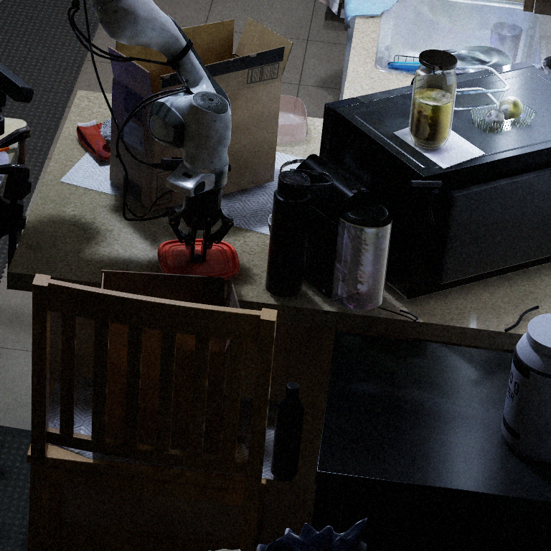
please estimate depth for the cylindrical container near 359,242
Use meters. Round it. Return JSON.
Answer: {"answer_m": 4.3}
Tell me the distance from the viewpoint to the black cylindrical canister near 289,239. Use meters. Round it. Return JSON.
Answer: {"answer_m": 4.4}
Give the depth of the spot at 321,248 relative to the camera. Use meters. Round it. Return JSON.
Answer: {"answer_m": 4.4}
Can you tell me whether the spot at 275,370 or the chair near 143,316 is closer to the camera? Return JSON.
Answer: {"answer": "chair near 143,316"}
